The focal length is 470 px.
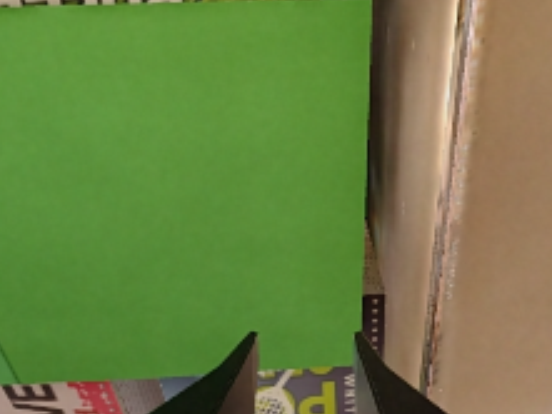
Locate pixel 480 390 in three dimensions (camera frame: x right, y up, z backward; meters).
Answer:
(0.098, -0.088, -0.211)

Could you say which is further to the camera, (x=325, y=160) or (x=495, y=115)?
(x=325, y=160)

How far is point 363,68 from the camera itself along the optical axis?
0.674 ft

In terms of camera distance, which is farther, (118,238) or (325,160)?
(118,238)

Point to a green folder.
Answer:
(31, 265)

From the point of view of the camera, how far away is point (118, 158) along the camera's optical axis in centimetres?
22.8

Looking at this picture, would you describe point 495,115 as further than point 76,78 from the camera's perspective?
No

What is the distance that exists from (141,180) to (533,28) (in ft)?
0.568

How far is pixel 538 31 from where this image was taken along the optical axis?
0.462ft

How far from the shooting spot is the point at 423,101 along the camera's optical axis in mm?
175

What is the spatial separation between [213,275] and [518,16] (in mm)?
184

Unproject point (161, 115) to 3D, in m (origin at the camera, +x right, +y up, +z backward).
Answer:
(-0.049, 0.039, -0.218)

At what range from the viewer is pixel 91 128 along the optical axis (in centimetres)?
22.2

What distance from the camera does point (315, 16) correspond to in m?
0.197

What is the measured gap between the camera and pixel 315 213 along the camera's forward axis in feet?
0.781

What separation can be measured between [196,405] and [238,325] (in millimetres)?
166

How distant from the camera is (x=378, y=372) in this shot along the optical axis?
0.396 feet

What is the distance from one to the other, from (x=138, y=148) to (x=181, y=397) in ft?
0.455
